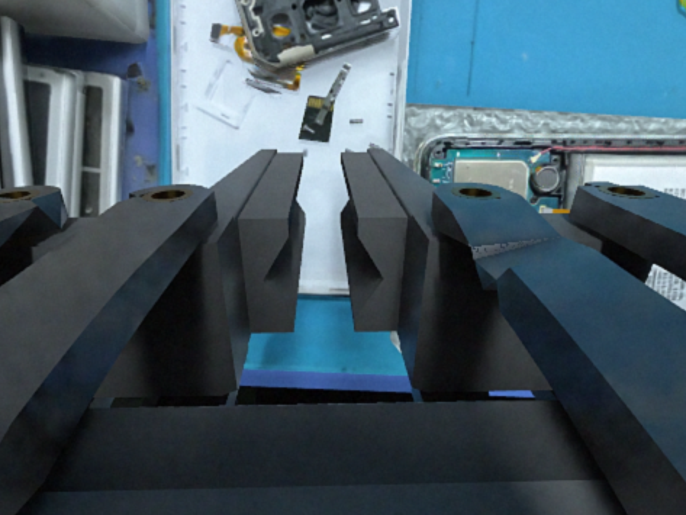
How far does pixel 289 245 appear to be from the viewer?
83mm

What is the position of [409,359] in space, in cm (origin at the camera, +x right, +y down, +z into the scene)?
(1.0, 1.5, 5.7)

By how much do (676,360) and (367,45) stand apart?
13.1 centimetres

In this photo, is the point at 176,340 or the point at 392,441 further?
the point at 176,340

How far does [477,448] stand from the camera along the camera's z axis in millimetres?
20

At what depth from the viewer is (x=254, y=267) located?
60mm

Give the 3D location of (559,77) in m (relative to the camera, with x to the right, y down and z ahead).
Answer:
(0.077, -0.064, 0.137)

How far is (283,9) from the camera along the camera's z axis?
0.388ft

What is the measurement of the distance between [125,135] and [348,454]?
0.490ft

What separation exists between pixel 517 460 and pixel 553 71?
0.15 meters

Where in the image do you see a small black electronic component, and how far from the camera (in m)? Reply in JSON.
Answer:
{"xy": [316, 105], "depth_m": 0.130}

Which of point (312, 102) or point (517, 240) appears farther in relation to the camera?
point (312, 102)

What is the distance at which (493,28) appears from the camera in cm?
13.4

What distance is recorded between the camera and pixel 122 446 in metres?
0.02

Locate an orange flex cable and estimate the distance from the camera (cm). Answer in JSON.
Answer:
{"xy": [231, 35], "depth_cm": 12.5}

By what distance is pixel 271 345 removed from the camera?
14.6cm

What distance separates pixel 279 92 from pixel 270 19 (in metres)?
0.02

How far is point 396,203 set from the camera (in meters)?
0.06

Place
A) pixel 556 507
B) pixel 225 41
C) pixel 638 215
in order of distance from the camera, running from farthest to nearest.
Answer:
pixel 225 41 > pixel 638 215 > pixel 556 507
